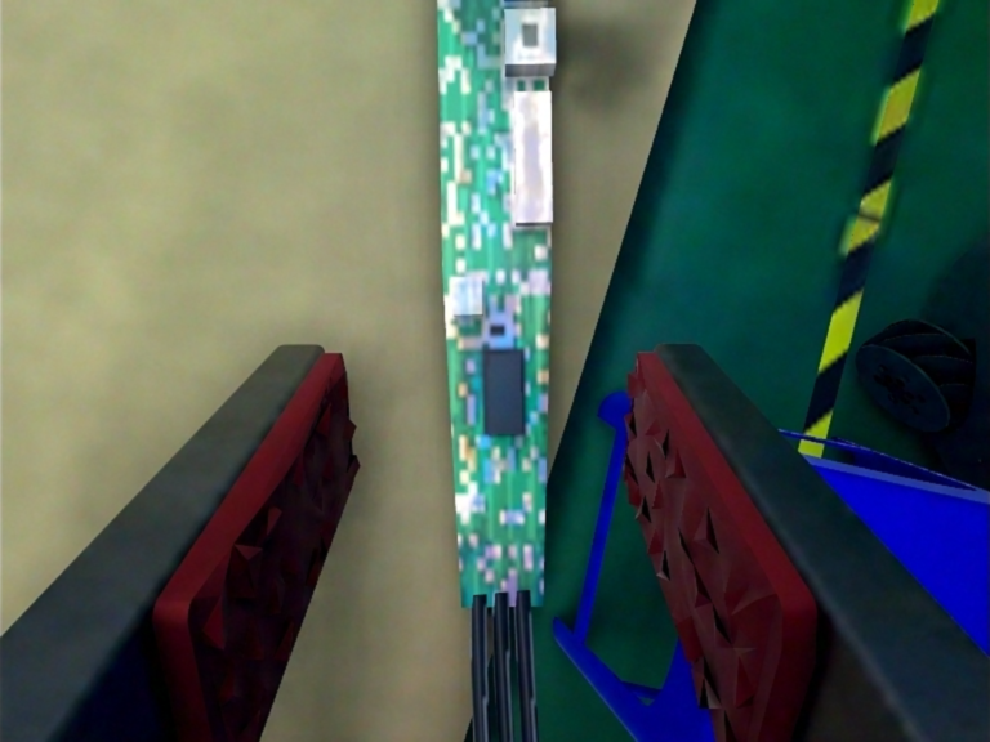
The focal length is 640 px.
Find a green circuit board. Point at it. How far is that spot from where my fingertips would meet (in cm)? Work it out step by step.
Where the fingertips would meet: pixel (489, 416), depth ≈ 7.5 cm
Green circuit board: pixel (494, 537), depth ≈ 8.8 cm
Forward = object depth − fingertip depth = 8.8 − 7.5 = 1.3 cm
Right of the fingertips ≈ 0.1 cm
Down from the fingertips ≈ 1.8 cm
Distance = √(forward² + right² + down²) = √(1.3² + 0.1² + 1.8²) = 2.2 cm
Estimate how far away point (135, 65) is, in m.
0.095
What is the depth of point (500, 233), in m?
0.086
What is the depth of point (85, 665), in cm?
3.1
